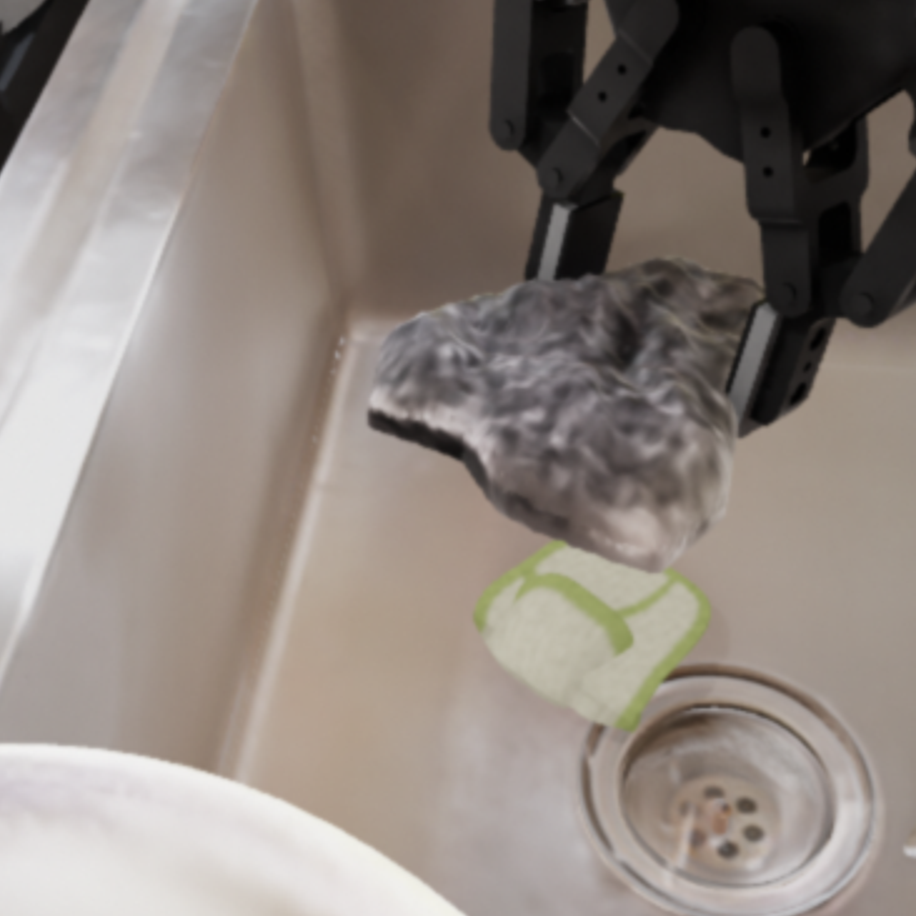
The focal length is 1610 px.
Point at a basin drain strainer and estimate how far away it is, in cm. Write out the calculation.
Pixel: (724, 809)
Edges: (618, 800), (832, 800)
Apparent size = 832 - 618 = 214 px
True size ≈ 8.4 cm
Distance = focal length * true size / apparent size = 1610 * 8.4 / 214 = 63.2 cm
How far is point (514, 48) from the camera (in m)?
0.416
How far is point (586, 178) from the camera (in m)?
0.417
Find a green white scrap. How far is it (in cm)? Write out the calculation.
Pixel: (586, 629)
Edges: (515, 568), (666, 675)
Apparent size = sqrt((666 - 515)^2 + (675 - 568)^2) = 185 px
True size ≈ 7.8 cm
Distance = focal length * true size / apparent size = 1610 * 7.8 / 185 = 67.9 cm
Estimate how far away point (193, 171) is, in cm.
58.5
